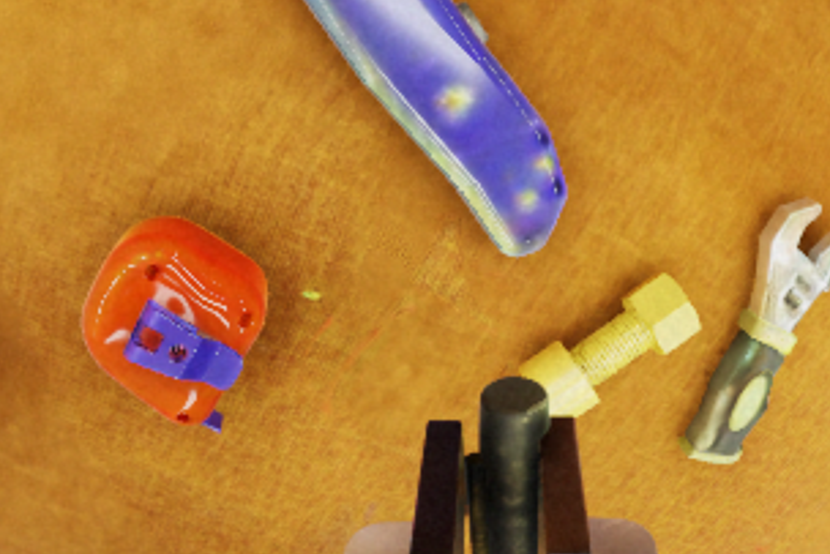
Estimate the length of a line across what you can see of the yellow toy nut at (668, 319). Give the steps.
Real size ≈ 2.6 cm
Opposite edges: (642, 284), (683, 340)
Size in pixels = √((683 − 642)² + (340 − 284)²) = 69 px
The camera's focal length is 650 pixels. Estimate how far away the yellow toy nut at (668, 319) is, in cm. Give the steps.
Depth = focal length × real size ÷ size in pixels = 650 × 2.6 ÷ 69 = 24.5 cm
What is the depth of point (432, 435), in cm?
12.3
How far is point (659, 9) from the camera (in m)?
0.208
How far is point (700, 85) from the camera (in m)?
0.224
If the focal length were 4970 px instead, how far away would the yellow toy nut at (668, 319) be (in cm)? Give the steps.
Depth = focal length × real size ÷ size in pixels = 4970 × 2.6 ÷ 69 = 187.3 cm
